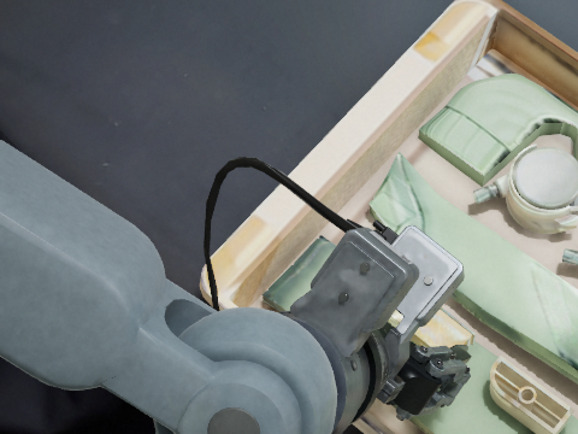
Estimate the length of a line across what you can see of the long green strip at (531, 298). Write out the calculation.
Real span ≈ 5.1 cm
Edges: (503, 335), (552, 271)
Span in the image = sqrt((552 - 503)^2 + (335 - 271)^2) = 81 px
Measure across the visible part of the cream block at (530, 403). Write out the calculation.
Real span ≈ 5.5 cm
Edges: (490, 373), (563, 427)
Span in the image = sqrt((563 - 490)^2 + (427 - 373)^2) = 91 px
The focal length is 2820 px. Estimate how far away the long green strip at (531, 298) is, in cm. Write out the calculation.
Depth = focal length * real span / span in the image = 2820 * 5.1 / 81 = 177.6 cm
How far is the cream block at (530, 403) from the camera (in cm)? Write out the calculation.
Depth = focal length * real span / span in the image = 2820 * 5.5 / 91 = 170.4 cm
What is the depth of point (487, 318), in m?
1.758
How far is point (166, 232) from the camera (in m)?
1.811
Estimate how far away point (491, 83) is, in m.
1.823
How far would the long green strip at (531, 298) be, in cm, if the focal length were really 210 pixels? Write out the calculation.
Depth = focal length * real span / span in the image = 210 * 5.1 / 81 = 13.2 cm
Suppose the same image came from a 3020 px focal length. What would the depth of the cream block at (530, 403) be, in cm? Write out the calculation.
Depth = focal length * real span / span in the image = 3020 * 5.5 / 91 = 182.5 cm
